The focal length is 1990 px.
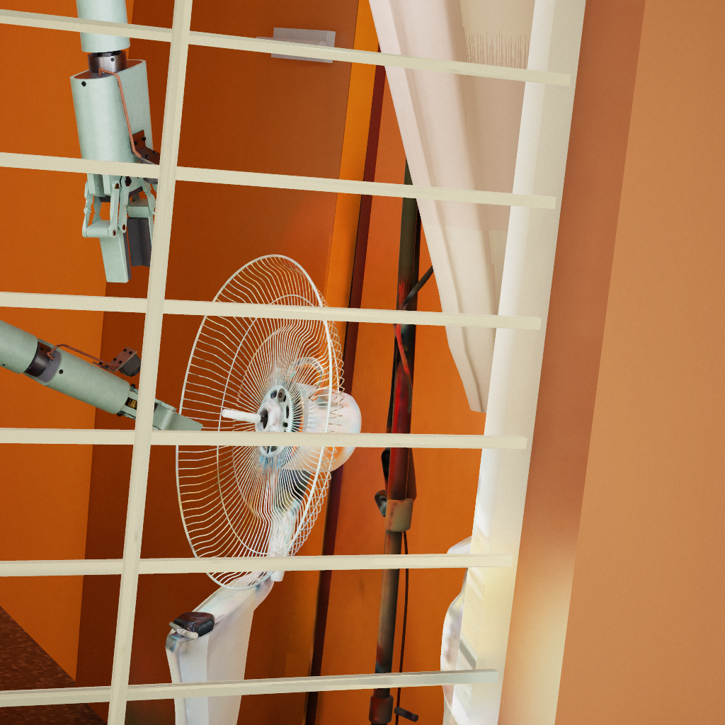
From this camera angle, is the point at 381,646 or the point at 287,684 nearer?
the point at 287,684

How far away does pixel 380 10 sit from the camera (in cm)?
168.9

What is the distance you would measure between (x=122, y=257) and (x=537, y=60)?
48.1 centimetres

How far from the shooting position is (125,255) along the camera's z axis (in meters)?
1.96

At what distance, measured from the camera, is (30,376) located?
2233mm

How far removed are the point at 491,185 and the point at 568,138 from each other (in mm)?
82

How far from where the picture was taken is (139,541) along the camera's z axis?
157.8 cm

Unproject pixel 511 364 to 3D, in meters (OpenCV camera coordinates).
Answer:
(0.129, 0.002, 1.725)

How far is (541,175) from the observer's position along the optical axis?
1.71 metres

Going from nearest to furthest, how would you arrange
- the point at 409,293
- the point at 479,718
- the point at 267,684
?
the point at 267,684, the point at 479,718, the point at 409,293

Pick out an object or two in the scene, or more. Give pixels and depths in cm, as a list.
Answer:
- black tripod stand [399, 476]: 205.9 cm

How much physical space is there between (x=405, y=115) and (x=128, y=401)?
66.8cm

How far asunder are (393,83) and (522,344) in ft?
0.82

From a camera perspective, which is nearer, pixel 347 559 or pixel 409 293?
pixel 347 559

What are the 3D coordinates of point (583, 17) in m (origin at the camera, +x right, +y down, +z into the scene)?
(0.188, -0.294, 1.696)

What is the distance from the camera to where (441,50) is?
5.573 ft

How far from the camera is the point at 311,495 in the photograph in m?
2.13

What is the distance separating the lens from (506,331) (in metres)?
1.74
